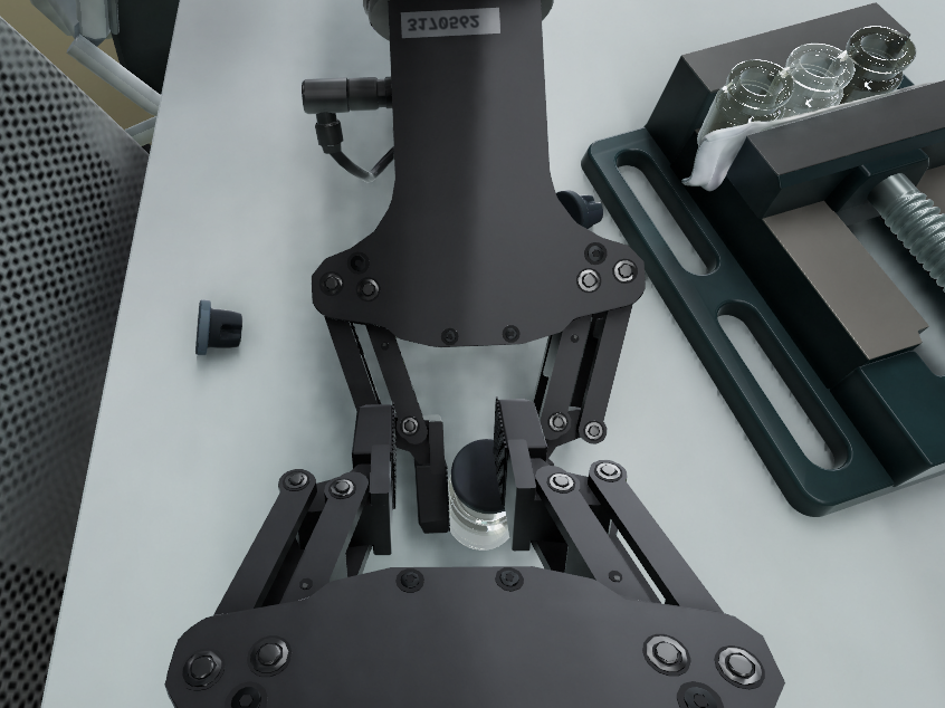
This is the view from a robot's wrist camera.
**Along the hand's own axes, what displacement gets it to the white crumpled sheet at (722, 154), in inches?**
4 to the right, 1 up, 4 forward

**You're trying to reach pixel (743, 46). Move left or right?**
right

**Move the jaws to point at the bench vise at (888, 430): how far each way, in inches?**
5 to the right, 1 down

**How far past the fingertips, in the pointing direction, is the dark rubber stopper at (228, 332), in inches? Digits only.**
3

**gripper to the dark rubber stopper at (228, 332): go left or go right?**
left

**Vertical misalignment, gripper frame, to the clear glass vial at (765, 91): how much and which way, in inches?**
2 up

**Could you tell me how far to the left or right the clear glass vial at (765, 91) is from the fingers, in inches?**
4 to the right

